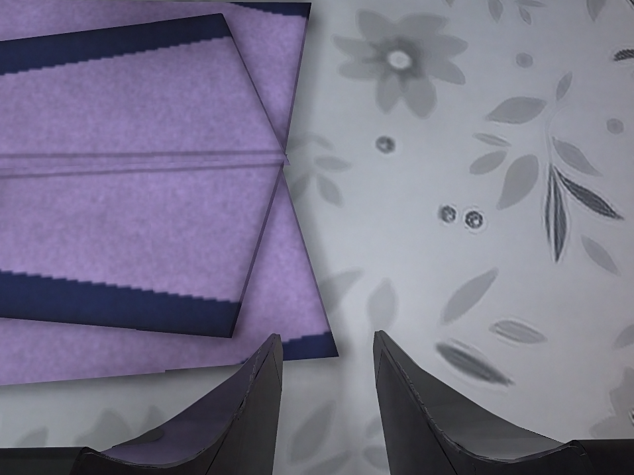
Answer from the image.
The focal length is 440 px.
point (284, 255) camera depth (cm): 18.5
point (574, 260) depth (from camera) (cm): 20.9
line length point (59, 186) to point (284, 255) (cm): 9.5
